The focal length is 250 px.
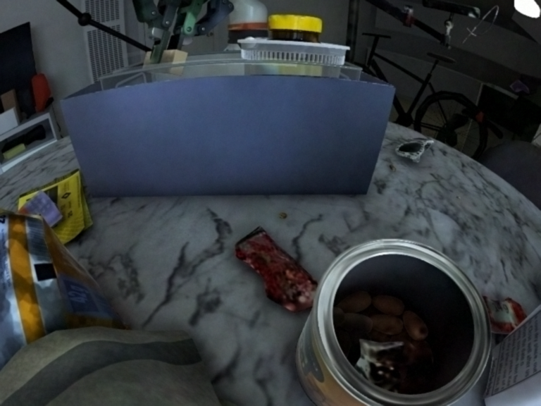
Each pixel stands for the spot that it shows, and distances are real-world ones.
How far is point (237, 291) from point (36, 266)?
125mm

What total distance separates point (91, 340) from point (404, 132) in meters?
0.524

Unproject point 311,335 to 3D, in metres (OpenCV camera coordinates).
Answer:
(0.016, 0.052, 0.089)

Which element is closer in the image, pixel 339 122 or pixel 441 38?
pixel 339 122

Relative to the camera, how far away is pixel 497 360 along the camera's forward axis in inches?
3.65

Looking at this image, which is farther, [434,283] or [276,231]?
[276,231]

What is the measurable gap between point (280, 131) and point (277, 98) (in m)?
0.029

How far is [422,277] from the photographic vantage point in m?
0.119

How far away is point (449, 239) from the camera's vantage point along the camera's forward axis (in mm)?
200

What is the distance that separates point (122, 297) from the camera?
0.146 m

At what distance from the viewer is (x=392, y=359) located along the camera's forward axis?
0.292 ft

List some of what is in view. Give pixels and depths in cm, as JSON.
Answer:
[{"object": "large box", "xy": [124, 125], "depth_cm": 18.6}, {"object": "sunglasses", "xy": [406, 147], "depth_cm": 32.9}, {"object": "red candy packet", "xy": [285, 282], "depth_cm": 15.8}]

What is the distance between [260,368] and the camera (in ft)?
0.388

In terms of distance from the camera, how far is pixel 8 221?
8.3 centimetres

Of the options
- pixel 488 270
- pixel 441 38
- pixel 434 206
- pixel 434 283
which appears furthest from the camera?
pixel 441 38

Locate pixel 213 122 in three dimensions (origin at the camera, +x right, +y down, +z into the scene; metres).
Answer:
(-0.047, -0.065, 0.193)

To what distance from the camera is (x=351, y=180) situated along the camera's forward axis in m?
0.239

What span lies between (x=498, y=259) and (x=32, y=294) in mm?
362
